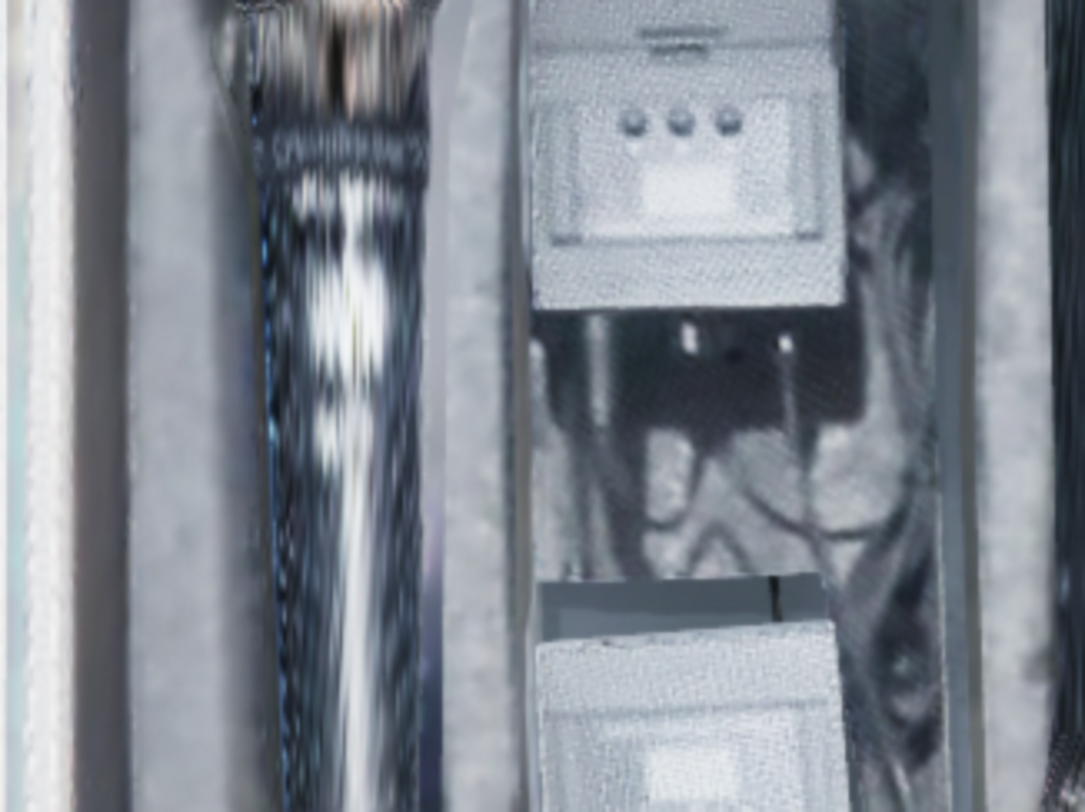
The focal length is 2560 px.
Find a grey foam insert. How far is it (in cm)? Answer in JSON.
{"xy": [191, 294], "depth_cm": 49.2}
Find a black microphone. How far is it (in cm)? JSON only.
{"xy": [324, 78], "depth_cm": 49.1}
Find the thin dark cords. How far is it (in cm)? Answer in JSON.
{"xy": [820, 420], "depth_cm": 49.7}
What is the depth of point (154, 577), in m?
0.489
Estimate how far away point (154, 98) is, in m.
0.497
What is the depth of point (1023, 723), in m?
0.460
